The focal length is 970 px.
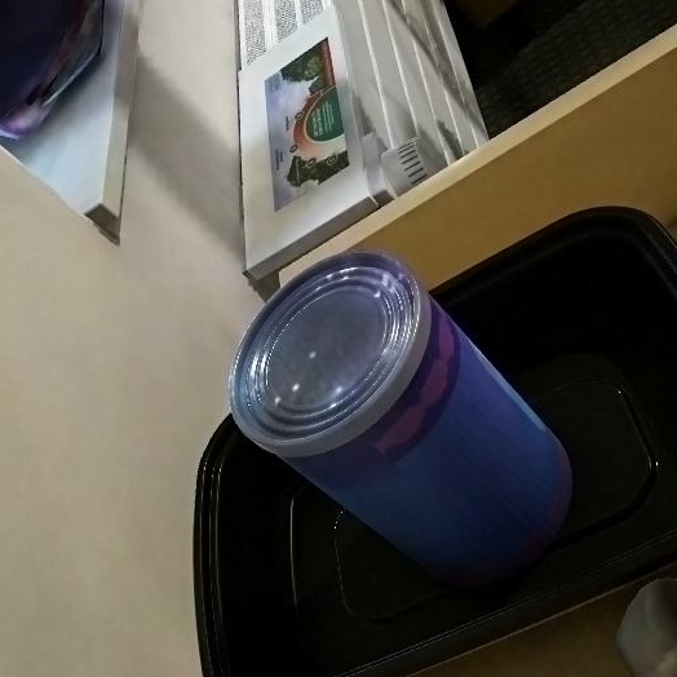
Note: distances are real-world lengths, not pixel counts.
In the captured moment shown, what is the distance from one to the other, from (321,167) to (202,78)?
0.633 feet

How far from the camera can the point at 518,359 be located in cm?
41.1

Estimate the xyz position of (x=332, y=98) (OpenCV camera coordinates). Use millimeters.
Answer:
(-5, -213, 870)

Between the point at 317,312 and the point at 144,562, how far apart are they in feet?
0.86

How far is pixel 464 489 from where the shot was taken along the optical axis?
0.32m

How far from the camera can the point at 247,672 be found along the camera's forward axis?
14.30 inches

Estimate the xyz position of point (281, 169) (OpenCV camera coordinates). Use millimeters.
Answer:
(-51, -148, 857)

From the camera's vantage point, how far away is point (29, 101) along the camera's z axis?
2.525ft

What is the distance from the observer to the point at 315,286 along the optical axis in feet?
1.09

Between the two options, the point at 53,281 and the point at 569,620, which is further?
the point at 53,281

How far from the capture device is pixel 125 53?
2.543 feet

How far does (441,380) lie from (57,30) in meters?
0.56

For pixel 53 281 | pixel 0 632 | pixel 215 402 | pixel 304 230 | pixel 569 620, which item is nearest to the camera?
pixel 569 620

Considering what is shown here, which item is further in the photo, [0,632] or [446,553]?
[0,632]

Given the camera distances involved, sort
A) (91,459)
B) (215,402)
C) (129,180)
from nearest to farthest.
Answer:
(91,459) → (215,402) → (129,180)

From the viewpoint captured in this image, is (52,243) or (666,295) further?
(52,243)

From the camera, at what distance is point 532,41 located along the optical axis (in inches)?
70.52

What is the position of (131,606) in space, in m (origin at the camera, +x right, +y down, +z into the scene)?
(-0.109, 0.141, 0.503)

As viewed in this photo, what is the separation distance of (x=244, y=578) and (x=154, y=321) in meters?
0.29

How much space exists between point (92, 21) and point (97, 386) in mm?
387

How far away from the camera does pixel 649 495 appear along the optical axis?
34.4 cm

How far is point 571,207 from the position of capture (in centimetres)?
63.6

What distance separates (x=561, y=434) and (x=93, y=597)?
0.25 meters
